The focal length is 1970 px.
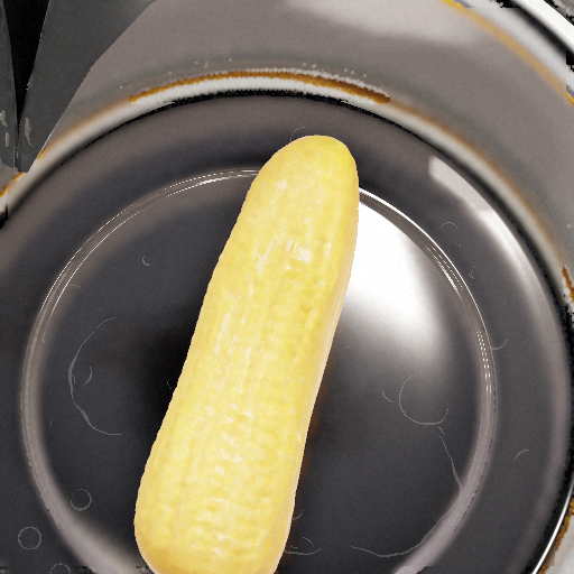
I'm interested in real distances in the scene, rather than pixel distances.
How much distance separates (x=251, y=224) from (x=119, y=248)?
0.048m

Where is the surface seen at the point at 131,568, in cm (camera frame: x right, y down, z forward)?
(-4.2, 7.7, 53.8)

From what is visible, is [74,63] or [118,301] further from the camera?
[118,301]

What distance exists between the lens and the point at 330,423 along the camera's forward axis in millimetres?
546

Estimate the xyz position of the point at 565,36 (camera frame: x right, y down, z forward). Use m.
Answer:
(0.070, -0.063, 0.493)

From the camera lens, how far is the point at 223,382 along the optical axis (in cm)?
51.2

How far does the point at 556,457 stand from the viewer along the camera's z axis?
0.548 meters

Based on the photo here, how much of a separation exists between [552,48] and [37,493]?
0.187 meters

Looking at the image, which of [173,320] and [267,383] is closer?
[267,383]

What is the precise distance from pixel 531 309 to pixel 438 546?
7.2 cm

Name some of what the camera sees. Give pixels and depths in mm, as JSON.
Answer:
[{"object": "yellow corn", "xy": [280, 247], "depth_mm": 522}]

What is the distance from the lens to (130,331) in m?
0.552

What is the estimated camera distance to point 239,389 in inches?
20.14

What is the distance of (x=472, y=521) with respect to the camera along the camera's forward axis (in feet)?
1.784

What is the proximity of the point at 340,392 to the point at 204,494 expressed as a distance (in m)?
0.062

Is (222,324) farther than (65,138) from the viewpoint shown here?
No

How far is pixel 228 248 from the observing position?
53.2cm

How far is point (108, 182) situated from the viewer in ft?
1.859
